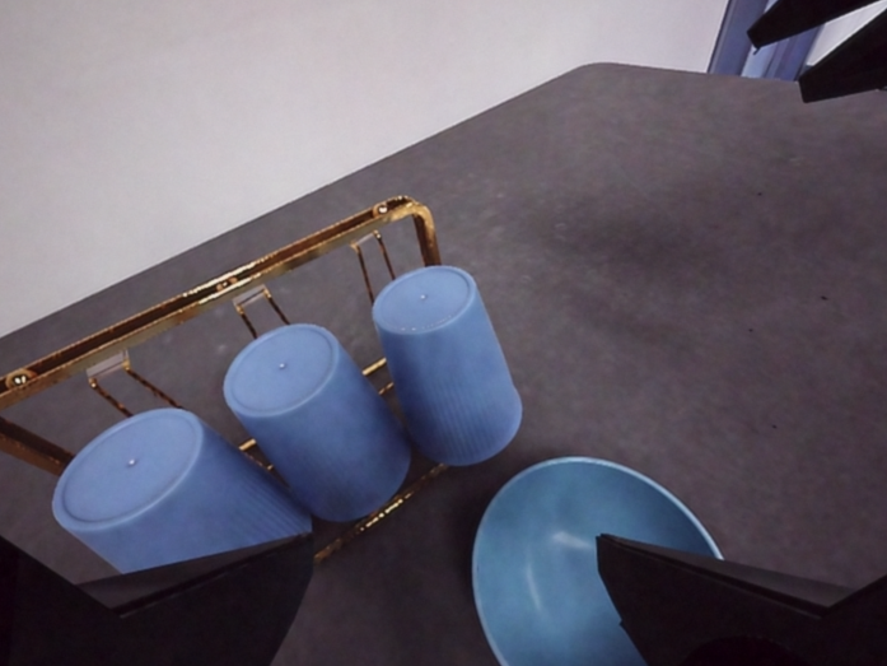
what length is the blue cup @ column 304, row 394
Answer:
126 mm
How far is the blue cup @ column 304, row 394 located from the gold wire cup rack @ column 355, row 232?
Answer:
90 mm
Please tell me the depth of the blue cup @ column 304, row 394 as seen from the camera.
Answer:
168 mm
